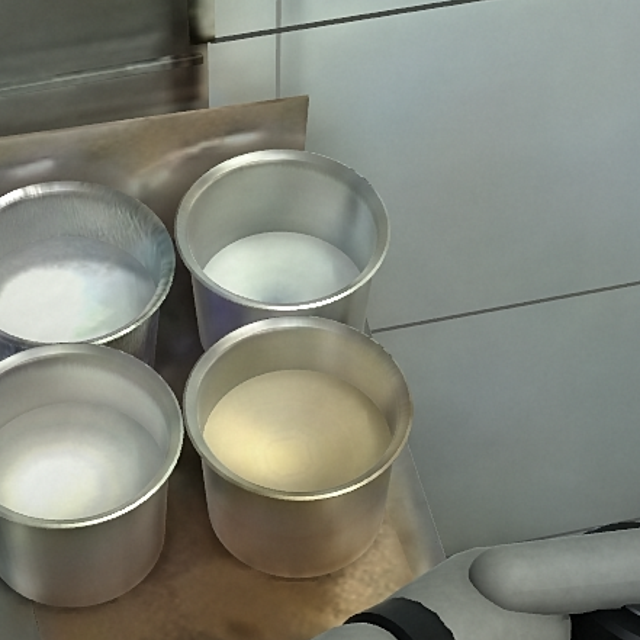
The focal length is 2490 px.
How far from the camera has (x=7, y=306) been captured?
4.720 ft

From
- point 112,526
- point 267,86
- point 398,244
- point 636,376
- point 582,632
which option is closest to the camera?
point 582,632

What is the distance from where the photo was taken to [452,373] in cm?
179.4

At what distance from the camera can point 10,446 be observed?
1371 millimetres

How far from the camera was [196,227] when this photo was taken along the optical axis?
145.8 cm

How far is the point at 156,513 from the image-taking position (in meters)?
1.342

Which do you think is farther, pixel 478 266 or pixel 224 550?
pixel 478 266

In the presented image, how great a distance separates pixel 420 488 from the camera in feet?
4.699

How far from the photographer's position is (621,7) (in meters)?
1.562

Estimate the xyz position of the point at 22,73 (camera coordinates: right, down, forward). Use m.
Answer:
(-0.176, -0.146, 1.473)

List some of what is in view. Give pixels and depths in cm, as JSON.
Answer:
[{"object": "metal seasoning tub", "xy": [84, 459], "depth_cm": 136.6}]

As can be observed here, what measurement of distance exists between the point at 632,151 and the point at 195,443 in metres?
0.471

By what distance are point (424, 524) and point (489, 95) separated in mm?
317

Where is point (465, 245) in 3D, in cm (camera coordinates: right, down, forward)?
(9.9, -5.0, 169.3)

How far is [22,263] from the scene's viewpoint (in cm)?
146.1

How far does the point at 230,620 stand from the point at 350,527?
0.085m

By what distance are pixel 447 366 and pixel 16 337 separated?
0.485 m

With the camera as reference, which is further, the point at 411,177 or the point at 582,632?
the point at 411,177
